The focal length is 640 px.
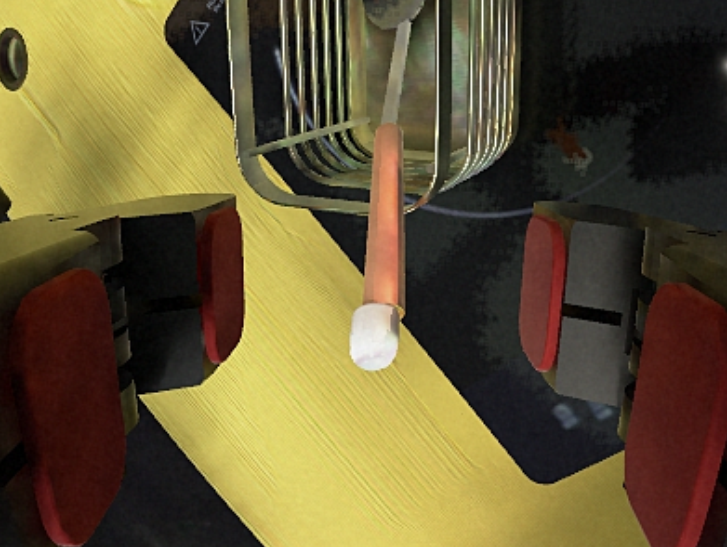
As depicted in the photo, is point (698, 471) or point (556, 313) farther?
point (556, 313)

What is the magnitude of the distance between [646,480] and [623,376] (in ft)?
0.16

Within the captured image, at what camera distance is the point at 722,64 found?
222mm

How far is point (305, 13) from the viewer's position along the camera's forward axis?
30.4 centimetres

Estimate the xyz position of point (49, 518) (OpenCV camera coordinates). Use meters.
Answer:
(-0.038, 0.028, 0.067)

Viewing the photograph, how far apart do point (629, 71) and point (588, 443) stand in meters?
0.18

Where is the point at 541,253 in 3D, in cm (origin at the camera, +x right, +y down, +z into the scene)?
(4.0, -0.5, 14.0)

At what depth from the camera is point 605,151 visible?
0.849 ft

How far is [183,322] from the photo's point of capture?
0.433 ft

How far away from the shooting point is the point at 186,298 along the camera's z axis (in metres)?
0.14

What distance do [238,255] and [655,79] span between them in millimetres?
185

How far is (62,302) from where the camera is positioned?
0.240 feet

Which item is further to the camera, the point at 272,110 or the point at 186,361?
the point at 272,110

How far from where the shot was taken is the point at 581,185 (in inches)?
10.59

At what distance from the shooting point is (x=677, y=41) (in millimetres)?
228

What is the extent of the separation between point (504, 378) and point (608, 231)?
209mm

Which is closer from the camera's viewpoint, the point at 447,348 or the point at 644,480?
the point at 644,480
